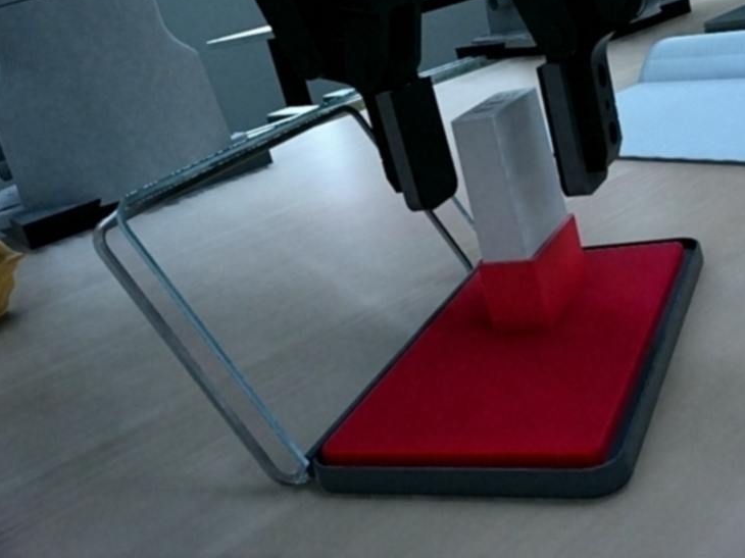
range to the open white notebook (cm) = 56.4
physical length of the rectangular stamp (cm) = 6.8
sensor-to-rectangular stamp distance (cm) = 24.6
